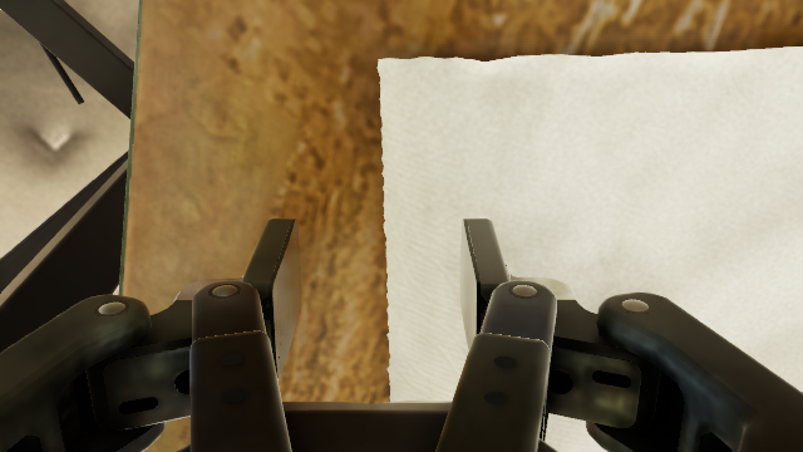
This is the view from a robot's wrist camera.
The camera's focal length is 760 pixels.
Teleop check — nudging the hand 47 cm forward, would it still be short of point (74, 279)?
No.
How far should the end effector advance along its axis to be level with point (235, 147)? Reply in plain English.
Roughly 2.0 cm.
How do I get my jaws over to point (208, 274)? Need all three directions. Reply in plain English.
Shift 4.8 cm to the left, 1.5 cm down and 2.1 cm forward.
